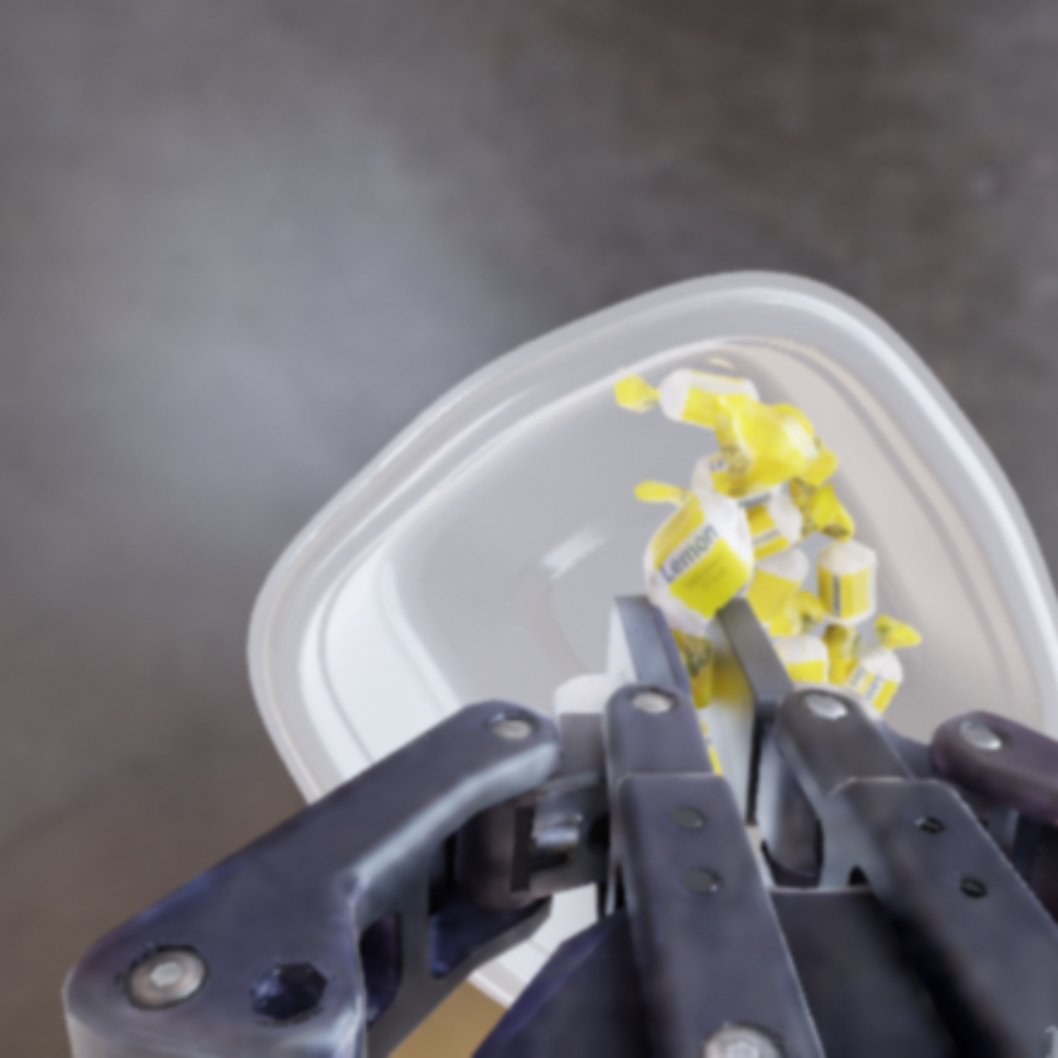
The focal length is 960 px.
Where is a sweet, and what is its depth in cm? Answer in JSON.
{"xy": [764, 451], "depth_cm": 15.2}
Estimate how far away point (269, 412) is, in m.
0.254
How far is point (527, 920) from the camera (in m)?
0.115
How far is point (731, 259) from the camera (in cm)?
24.9
